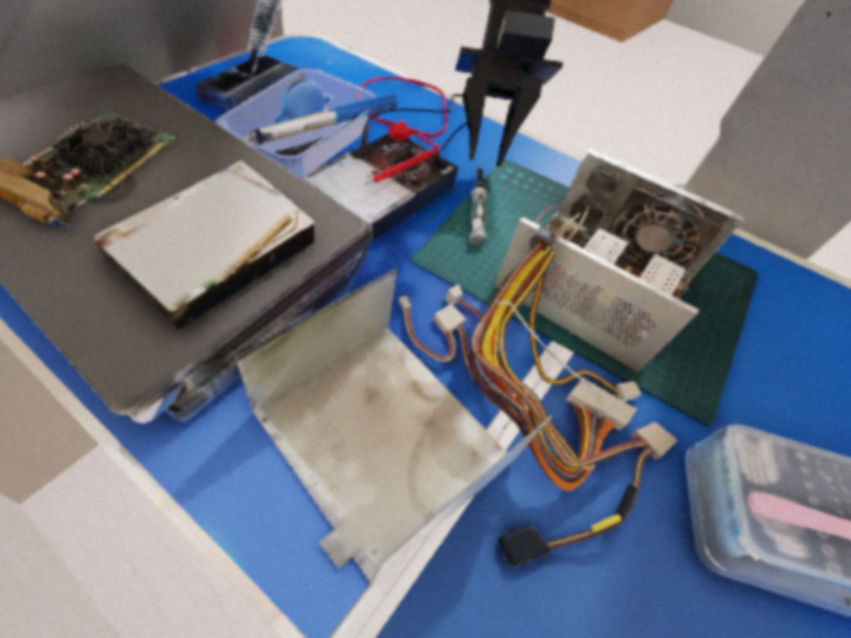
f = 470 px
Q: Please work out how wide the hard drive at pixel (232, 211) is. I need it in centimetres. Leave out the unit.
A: 14.0
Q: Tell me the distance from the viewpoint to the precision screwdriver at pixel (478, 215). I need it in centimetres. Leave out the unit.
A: 49.5
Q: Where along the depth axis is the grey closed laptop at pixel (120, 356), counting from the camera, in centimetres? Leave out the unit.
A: 32.7
